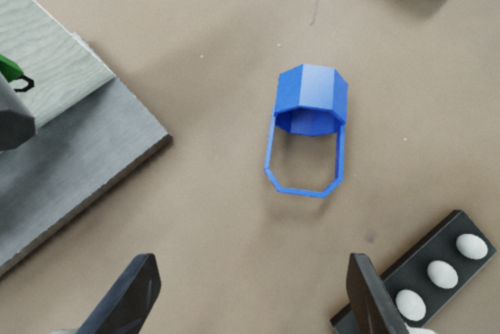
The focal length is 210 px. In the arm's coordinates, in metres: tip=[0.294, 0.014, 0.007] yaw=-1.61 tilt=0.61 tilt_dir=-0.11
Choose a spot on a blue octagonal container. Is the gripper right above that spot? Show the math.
Blue octagonal container: pixel (317, 96)
Where the gripper would land: (258, 230)
Gap right in the image ≈ 0.045 m
Gap up in the image ≈ 0.103 m
Image right, in the arm's axes = (cos(yaw), sin(yaw)) = (cos(-1.61), sin(-1.61)) = (-0.039, -0.999)
Image up, in the arm's axes = (-sin(yaw), cos(yaw)) = (0.999, -0.039)
Move = gap right × image right + gap up × image up = 0.045 × (-0.039, -0.999) + 0.103 × (0.999, -0.039) = (0.101, -0.049) m
New position = tip + move = (0.294, 0.014) + (0.101, -0.049) = (0.395, -0.035) m
Distance to move = √(0.101² + (-0.049)²) = 0.112 m
Lined up (within 0.02 m)? 0.112 ≥ 0.02, so no
